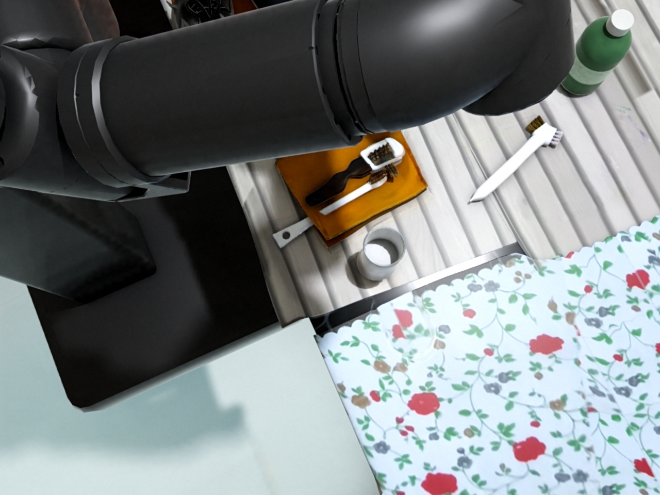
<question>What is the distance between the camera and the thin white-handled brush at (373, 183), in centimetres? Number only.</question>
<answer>97.6</answer>
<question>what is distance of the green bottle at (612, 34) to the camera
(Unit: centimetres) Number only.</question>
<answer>88.0</answer>
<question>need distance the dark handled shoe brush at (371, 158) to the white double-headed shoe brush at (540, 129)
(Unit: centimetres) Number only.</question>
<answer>24.7</answer>
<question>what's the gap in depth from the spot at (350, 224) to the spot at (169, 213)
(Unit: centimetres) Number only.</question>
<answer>57.5</answer>
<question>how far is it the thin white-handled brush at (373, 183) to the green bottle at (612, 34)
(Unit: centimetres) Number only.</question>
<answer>36.2</answer>
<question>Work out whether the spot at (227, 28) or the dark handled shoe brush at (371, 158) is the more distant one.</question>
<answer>dark handled shoe brush at (371, 158)</answer>
